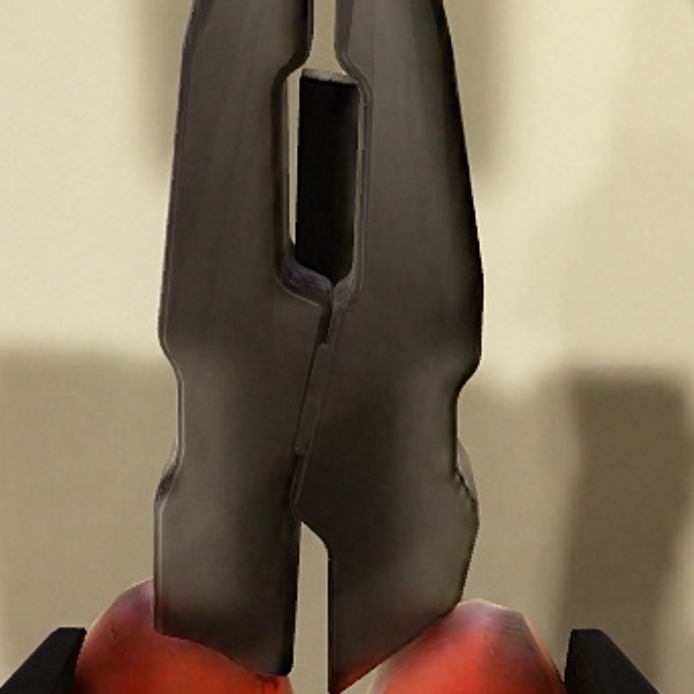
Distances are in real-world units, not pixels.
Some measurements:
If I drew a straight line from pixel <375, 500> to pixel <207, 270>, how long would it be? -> Around 25 millimetres.
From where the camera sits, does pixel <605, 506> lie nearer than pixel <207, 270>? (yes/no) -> No.
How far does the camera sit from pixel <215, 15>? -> Around 92 millimetres.
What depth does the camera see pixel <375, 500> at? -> Around 106 millimetres.
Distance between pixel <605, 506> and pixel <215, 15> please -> Around 109 millimetres.
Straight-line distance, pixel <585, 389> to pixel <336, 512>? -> Around 72 millimetres.
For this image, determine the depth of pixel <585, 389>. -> Around 169 millimetres.
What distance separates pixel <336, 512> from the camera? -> Around 106 millimetres.
